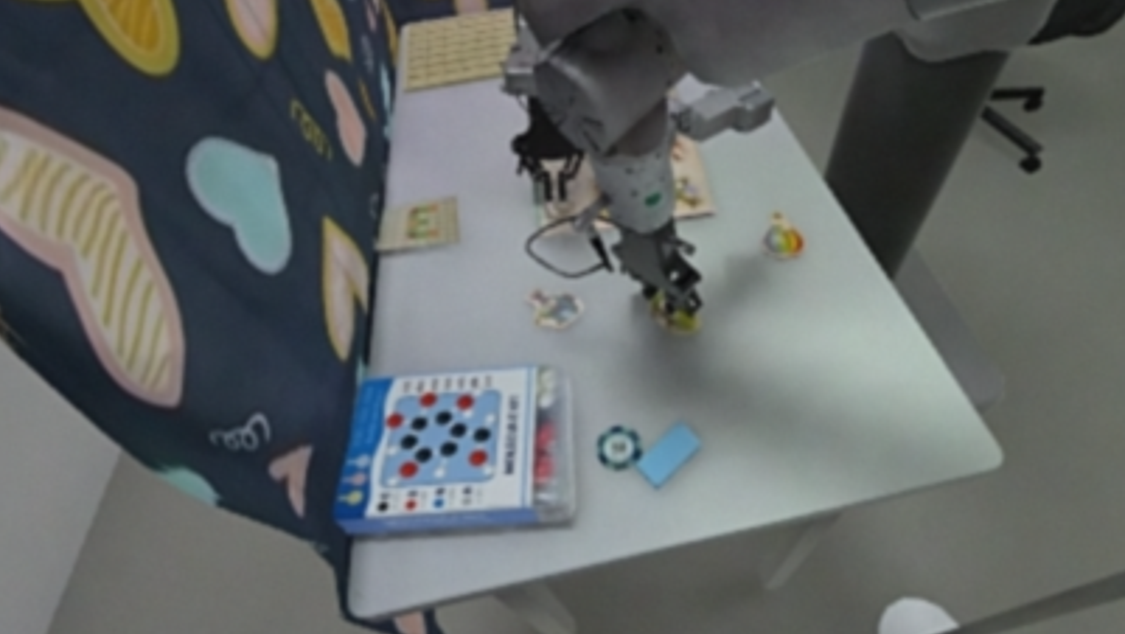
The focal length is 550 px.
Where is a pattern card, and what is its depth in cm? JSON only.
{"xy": [402, 228], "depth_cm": 66.1}
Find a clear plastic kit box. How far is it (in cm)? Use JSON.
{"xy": [520, 514], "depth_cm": 43.3}
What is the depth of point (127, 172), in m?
0.28
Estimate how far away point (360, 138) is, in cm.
59.0
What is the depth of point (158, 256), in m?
0.28
